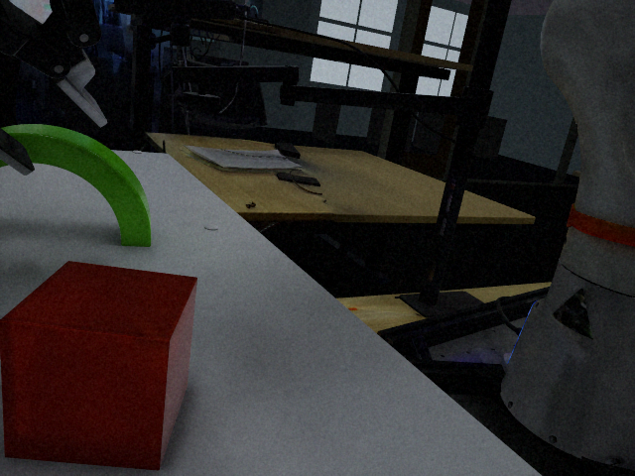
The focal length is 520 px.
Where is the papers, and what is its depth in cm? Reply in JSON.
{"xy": [269, 163], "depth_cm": 175.6}
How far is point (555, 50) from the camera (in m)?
0.43
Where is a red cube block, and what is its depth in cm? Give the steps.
Location: (126, 391)
Endpoints: (83, 463), (102, 264)
Apparent size = √((102 - 83)² + (463 - 264)²) = 200 px
Physical size ≈ 7.0 cm
Distance = focal length × physical size / apparent size = 520 × 7.0 / 200 = 18.2 cm
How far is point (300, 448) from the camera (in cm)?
19.7
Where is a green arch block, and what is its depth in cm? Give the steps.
Location: (87, 155)
Endpoints: (36, 124), (150, 229)
Apparent size = √((150 - 36)² + (229 - 124)²) = 155 px
Physical size ≈ 10.0 cm
Distance = focal length × physical size / apparent size = 520 × 10.0 / 155 = 33.5 cm
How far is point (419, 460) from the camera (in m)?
0.20
